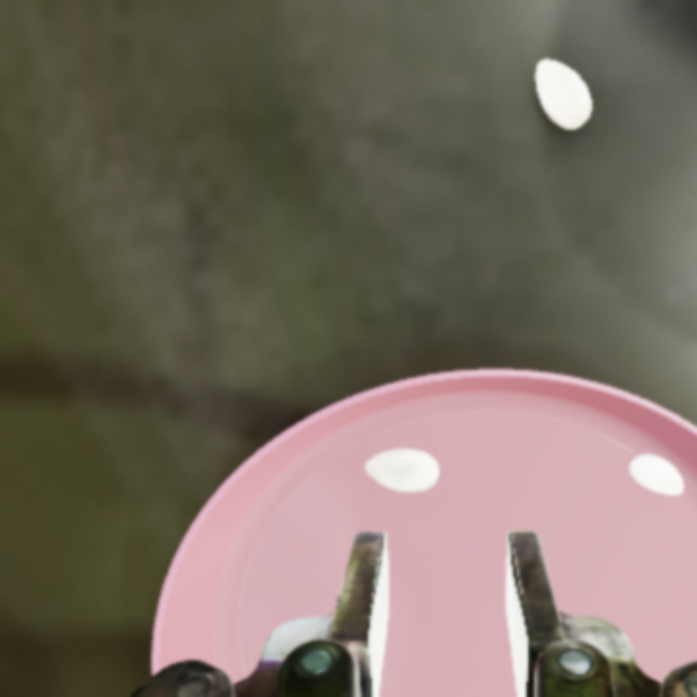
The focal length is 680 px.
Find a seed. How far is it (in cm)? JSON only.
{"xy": [655, 471], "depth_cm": 19.1}
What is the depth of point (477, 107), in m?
0.17
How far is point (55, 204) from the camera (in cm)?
17.9
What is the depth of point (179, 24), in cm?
16.8
